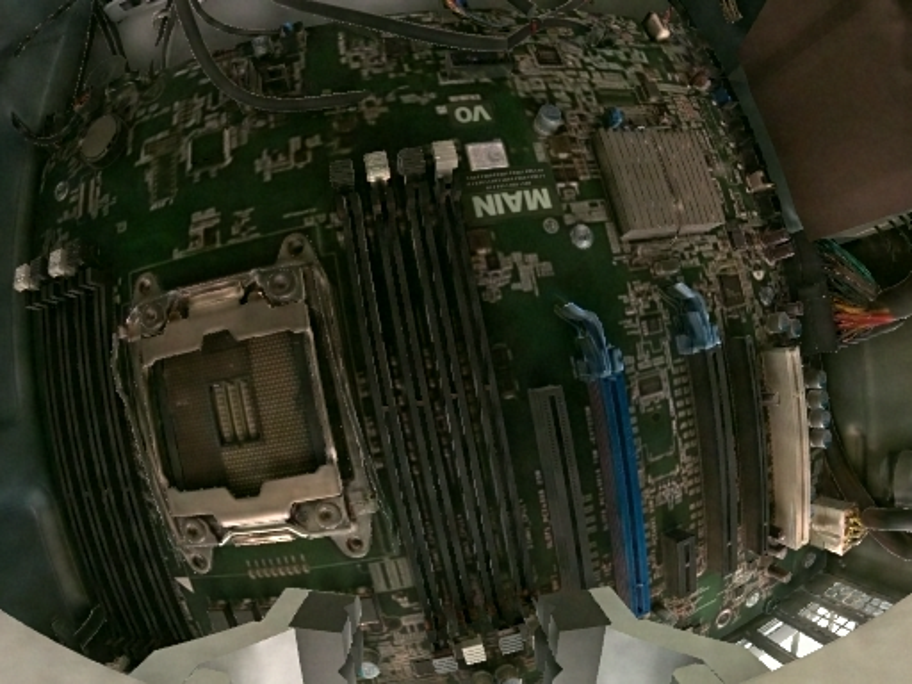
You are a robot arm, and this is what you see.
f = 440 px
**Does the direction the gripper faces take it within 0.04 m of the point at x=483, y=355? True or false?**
False

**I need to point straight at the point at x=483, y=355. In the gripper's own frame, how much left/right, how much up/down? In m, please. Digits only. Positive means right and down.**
(+0.011, -0.058)

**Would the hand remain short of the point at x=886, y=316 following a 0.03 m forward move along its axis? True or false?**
False

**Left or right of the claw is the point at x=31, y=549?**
left

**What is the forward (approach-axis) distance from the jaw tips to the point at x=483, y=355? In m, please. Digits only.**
0.049

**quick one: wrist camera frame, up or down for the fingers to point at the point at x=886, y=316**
up

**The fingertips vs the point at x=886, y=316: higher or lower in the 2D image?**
Lower

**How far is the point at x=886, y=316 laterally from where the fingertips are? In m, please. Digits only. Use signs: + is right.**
+0.162

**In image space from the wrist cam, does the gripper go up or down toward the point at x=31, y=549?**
down

